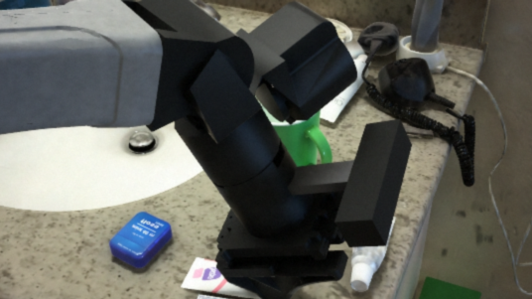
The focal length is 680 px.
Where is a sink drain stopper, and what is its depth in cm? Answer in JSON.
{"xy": [142, 143], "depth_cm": 99.3}
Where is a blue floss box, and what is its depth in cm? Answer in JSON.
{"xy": [145, 242], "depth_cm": 63.5}
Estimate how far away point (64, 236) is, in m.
0.673
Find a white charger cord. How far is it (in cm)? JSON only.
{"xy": [478, 81], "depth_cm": 81.1}
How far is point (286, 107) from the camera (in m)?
0.456
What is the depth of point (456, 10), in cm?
83.9
